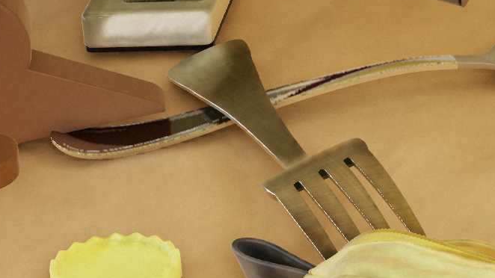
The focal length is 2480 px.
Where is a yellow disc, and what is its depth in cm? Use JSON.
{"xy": [117, 271], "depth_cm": 59.8}
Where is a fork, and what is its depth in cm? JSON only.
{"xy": [240, 99], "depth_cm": 67.9}
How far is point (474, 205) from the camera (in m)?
0.632
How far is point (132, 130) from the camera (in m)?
0.689
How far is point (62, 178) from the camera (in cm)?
66.7
